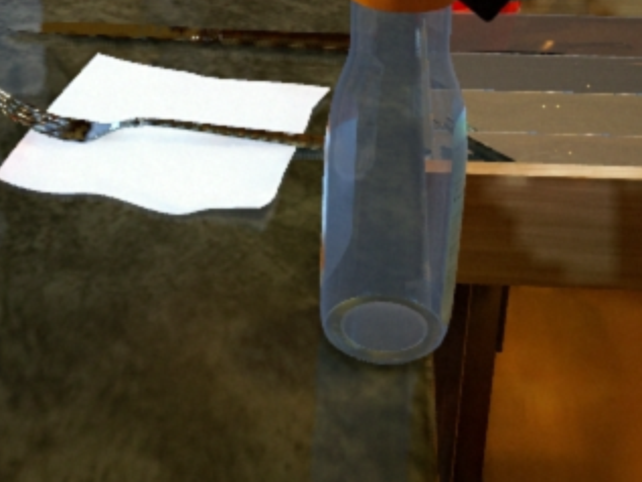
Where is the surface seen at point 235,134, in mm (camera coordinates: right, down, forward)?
(-46, -58, 828)

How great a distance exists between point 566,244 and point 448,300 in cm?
38.7

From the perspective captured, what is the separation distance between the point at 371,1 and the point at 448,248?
0.115 meters

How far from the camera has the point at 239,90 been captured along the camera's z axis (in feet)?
2.923

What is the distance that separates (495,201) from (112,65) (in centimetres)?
27.3

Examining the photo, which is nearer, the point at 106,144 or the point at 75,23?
the point at 106,144

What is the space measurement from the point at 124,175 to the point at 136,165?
0.042 ft

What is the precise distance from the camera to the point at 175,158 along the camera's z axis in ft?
2.672

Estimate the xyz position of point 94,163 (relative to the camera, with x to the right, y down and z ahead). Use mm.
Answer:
(-120, -41, 807)

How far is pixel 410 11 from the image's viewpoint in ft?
1.900

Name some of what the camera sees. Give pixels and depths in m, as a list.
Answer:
- clear bottle (381, 292): 0.636 m
- fork (79, 130): 0.831 m

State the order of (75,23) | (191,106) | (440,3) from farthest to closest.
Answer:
1. (75,23)
2. (191,106)
3. (440,3)

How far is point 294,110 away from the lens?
2.853 ft

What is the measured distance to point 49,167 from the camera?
0.801 metres

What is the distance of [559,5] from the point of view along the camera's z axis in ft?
4.560

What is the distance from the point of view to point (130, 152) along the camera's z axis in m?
0.819

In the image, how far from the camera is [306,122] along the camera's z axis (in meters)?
0.855

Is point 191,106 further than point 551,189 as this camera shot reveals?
No
